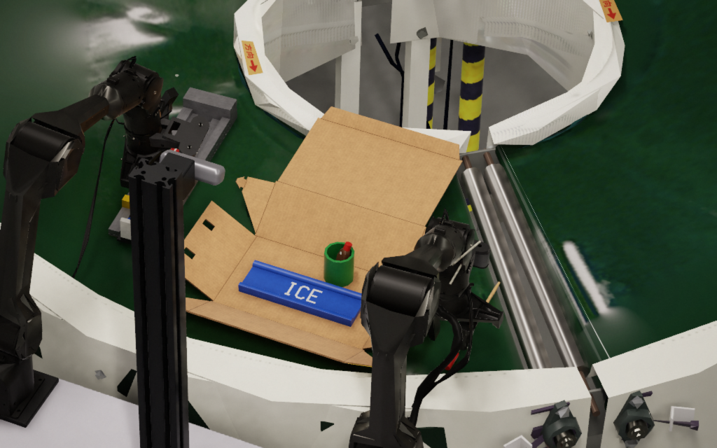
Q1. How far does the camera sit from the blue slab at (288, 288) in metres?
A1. 4.38 m.

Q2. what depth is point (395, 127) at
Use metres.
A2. 4.57 m.

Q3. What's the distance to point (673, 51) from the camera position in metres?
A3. 4.84 m.

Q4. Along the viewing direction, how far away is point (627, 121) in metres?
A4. 4.70 m.

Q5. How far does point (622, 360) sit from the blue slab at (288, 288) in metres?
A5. 0.53 m.

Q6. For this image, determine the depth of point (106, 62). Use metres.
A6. 4.79 m.

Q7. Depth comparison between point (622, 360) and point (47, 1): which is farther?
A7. Point (47, 1).

